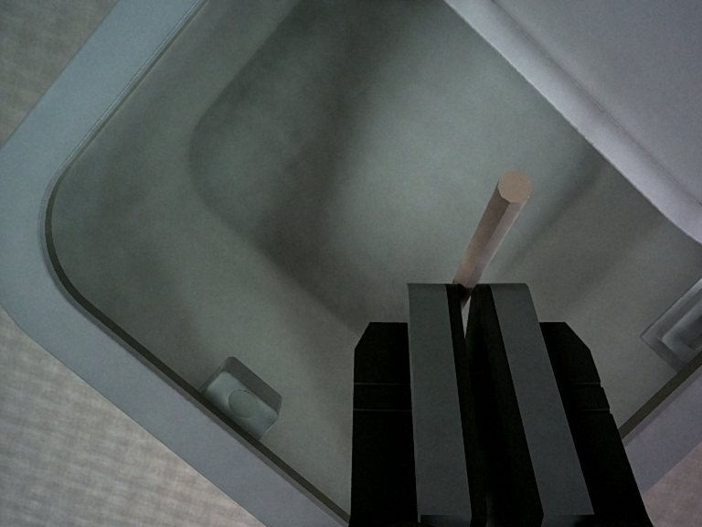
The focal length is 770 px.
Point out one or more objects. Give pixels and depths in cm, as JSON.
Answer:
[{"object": "thin brown stick", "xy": [476, 256], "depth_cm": 9.0}]

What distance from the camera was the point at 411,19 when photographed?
294 mm

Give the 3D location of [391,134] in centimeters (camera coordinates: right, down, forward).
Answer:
(1.6, -5.1, 30.4)

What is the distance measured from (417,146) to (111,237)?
0.457 ft

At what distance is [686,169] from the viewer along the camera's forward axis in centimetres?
16.1

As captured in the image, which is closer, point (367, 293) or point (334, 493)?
point (334, 493)

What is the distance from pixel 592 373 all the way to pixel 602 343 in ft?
0.394

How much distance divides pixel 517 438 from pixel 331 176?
232 mm

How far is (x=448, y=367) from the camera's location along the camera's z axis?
3.57 inches

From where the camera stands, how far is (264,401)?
16.2 centimetres

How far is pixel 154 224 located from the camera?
0.239 m

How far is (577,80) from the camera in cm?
16.3

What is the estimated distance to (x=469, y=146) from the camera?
30.5 centimetres

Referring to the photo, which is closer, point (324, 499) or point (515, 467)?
point (515, 467)

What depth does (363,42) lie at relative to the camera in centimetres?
29.6

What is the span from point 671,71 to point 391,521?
96mm

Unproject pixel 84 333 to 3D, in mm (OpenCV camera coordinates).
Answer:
(-52, 14, 151)

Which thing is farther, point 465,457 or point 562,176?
point 562,176
